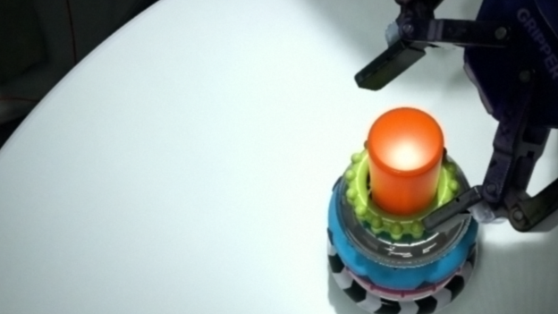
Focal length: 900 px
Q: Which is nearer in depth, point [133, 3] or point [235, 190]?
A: Point [235, 190] is the nearer one.
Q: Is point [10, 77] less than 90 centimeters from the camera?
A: No
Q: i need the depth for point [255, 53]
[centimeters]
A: Point [255, 53] sits about 72.9 centimeters away.
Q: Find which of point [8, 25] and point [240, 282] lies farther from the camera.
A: I think point [8, 25].
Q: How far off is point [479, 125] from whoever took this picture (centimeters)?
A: I'd say 68.1 centimeters.
